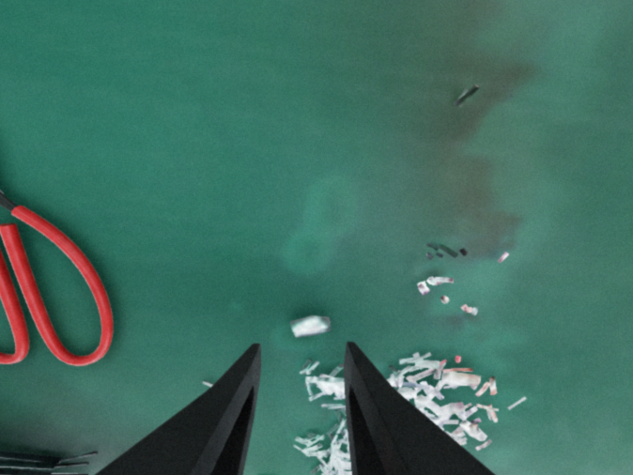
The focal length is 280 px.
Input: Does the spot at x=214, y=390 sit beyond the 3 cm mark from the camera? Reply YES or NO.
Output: YES
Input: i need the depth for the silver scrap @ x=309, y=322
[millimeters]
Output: 130
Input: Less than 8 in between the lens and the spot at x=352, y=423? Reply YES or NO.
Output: YES
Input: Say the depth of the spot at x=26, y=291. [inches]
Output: 4.8
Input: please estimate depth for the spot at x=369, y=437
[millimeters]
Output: 87
